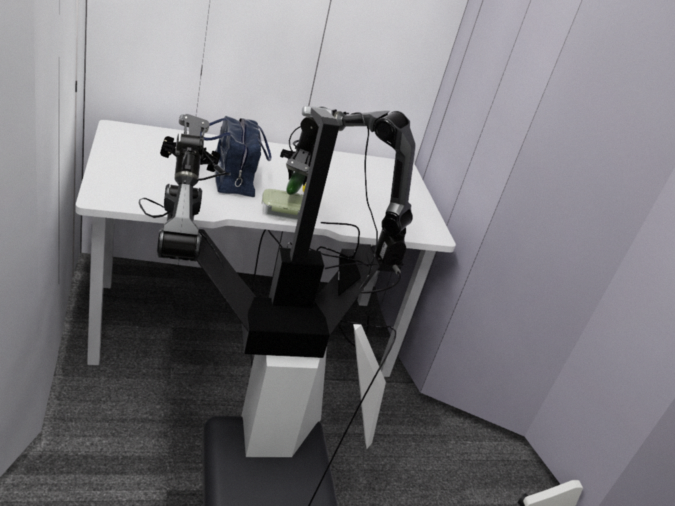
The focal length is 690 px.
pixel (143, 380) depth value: 2.43 m.
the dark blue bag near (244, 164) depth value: 2.18 m.
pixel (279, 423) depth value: 2.00 m.
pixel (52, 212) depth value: 1.93 m.
